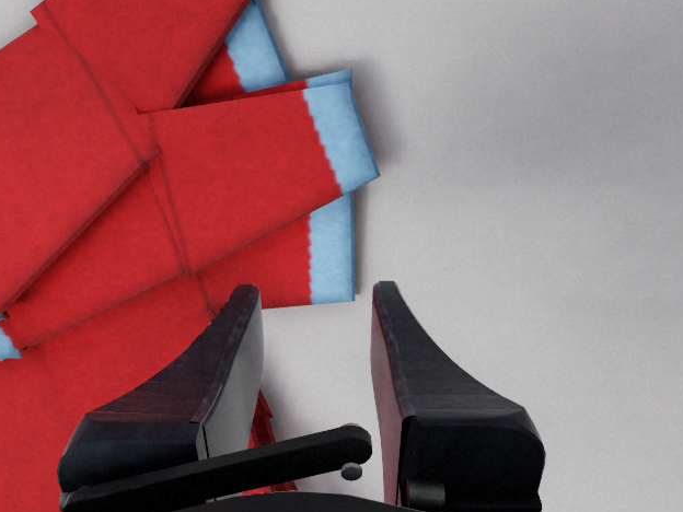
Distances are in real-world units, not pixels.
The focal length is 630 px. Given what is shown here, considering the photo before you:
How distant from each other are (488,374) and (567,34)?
0.126 metres

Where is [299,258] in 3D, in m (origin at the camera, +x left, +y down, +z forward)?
(0.015, 0.001, 0.226)

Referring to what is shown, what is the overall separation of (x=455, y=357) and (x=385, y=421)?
110mm

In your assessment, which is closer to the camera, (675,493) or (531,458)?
(531,458)

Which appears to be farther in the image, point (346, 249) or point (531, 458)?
point (346, 249)

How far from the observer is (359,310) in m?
0.239

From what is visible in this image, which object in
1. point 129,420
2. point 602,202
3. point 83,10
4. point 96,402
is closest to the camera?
point 129,420

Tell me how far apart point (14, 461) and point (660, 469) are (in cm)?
26.2

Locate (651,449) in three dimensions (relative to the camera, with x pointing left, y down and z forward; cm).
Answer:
(-12.5, 7.8, 25.3)

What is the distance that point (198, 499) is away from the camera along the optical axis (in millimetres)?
98

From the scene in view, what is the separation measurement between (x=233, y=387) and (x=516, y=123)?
0.443ft

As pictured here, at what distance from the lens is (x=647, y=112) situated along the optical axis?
0.210 meters

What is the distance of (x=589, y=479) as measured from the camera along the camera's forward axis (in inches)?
10.23

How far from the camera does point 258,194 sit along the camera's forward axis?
0.696ft

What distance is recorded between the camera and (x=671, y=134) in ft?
0.695

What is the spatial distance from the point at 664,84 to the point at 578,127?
0.030 meters

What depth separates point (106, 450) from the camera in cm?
10.1

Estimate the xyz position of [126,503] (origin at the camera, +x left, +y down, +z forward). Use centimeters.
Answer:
(3.4, 3.9, 9.9)

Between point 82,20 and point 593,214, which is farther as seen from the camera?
point 593,214

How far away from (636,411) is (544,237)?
0.083 m

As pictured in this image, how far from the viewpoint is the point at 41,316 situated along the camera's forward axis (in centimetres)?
23.2

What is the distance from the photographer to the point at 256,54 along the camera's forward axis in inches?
8.08

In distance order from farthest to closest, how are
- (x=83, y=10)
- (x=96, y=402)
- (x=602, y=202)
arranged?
(x=96, y=402) → (x=602, y=202) → (x=83, y=10)
